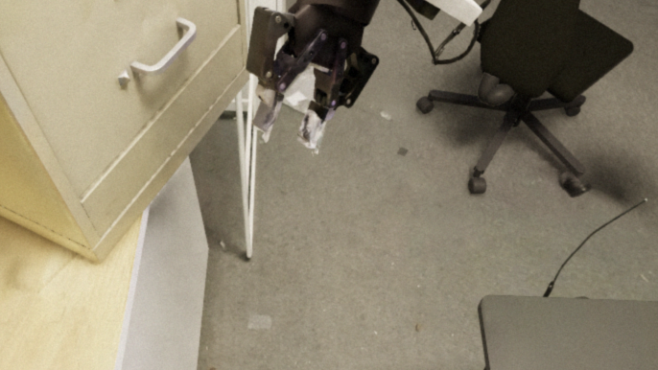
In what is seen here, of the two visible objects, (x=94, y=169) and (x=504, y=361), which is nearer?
(x=94, y=169)

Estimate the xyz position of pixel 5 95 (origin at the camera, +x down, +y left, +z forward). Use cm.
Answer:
(-7.4, 26.8, 46.3)

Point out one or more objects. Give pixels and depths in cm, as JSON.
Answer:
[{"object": "chair", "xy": [561, 59], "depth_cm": 155.2}]

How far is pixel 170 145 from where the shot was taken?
76.1 cm

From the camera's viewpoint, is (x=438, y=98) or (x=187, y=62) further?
(x=438, y=98)

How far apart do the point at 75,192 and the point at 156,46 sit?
0.618 feet

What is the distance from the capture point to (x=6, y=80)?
1.500 ft

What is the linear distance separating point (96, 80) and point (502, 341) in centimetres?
64.9

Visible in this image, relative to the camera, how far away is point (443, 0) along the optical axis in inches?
17.72

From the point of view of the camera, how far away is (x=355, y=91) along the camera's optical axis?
0.55m

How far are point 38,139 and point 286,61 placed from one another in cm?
24.3

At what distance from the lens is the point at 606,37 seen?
5.797 feet

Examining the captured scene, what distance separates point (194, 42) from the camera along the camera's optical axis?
2.352ft

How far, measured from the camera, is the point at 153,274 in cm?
93.4

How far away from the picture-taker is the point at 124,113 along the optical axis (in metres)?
0.64

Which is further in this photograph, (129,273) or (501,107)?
(501,107)

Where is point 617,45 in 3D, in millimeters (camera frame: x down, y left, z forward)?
(-446, -921, 1749)

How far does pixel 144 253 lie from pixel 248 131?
749 millimetres
